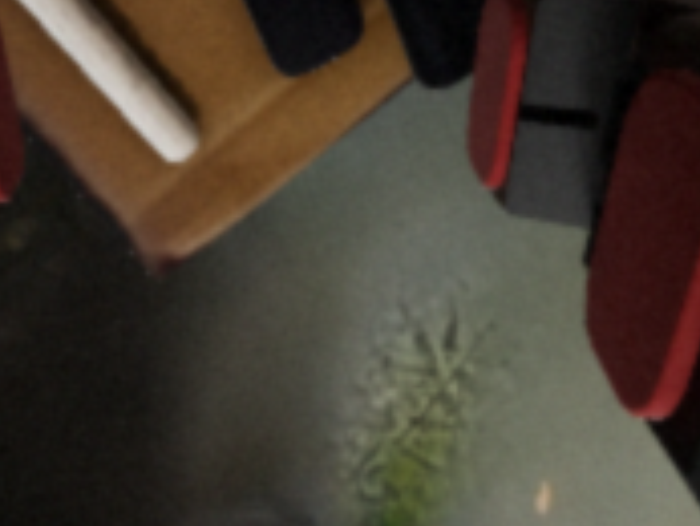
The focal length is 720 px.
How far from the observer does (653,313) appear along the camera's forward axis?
7.9 centimetres

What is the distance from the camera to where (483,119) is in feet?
0.495

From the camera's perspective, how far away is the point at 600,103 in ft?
0.422

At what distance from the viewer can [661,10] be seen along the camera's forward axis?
0.106 metres

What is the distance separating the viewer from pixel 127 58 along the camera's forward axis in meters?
0.258

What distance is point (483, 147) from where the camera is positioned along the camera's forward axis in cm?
15.0

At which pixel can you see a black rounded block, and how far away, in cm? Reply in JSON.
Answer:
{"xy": [439, 18], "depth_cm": 27.3}

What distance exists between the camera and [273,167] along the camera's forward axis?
0.306 m

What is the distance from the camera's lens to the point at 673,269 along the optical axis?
0.248 feet
